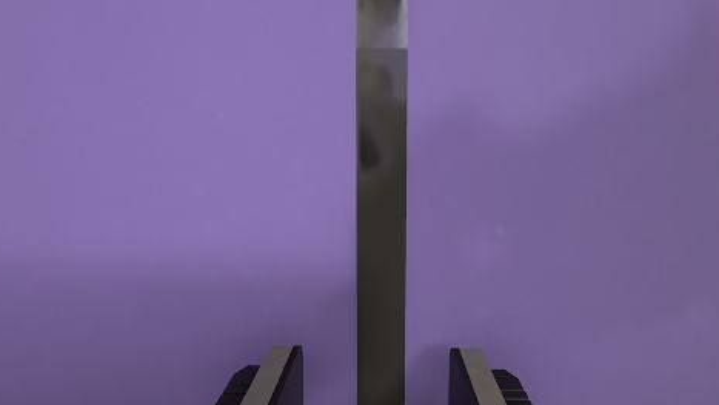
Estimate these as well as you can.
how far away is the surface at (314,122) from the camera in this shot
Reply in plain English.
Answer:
About 16 cm.
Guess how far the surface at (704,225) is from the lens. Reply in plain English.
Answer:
Approximately 16 cm.
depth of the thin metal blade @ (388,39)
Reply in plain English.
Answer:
15 cm, roughly.
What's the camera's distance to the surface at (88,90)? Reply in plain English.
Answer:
The surface at (88,90) sits about 16 cm away.
